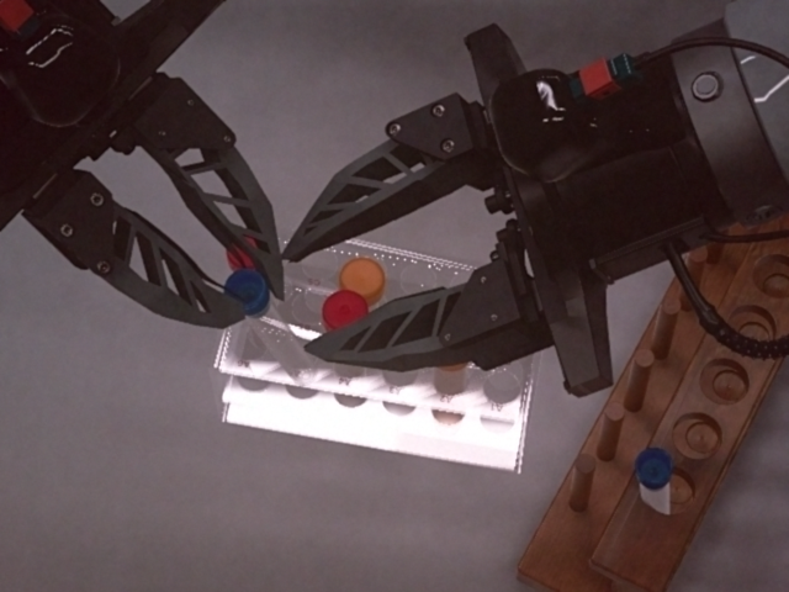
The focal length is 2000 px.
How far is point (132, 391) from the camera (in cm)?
100.5
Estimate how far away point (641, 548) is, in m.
0.883
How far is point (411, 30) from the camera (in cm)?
109.2
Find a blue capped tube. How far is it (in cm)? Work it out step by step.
Location: (276, 339)
Endpoints: (271, 352), (297, 335)
Size in the image = √((297 - 271)² + (352 - 335)²) = 31 px
True size ≈ 1.3 cm
Distance from the camera = focal length · true size / size in the image = 2000 · 1.3 / 31 = 83.9 cm
